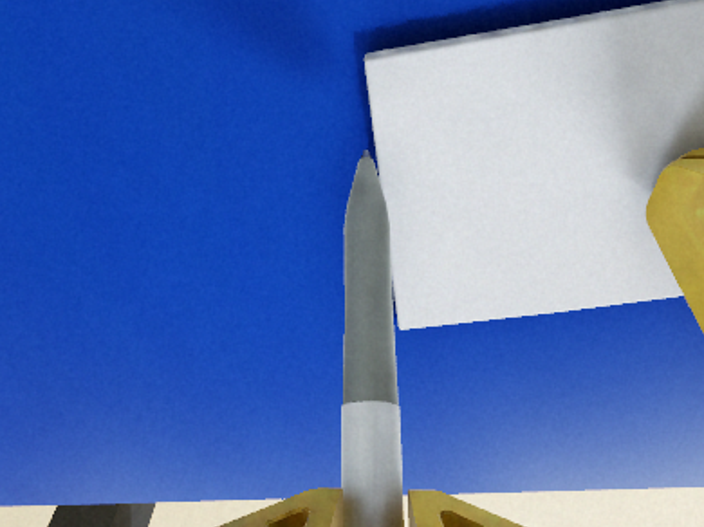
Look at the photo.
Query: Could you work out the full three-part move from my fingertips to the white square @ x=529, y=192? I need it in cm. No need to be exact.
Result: 4 centimetres to the right, 4 centimetres up and 6 centimetres forward in the gripper frame.
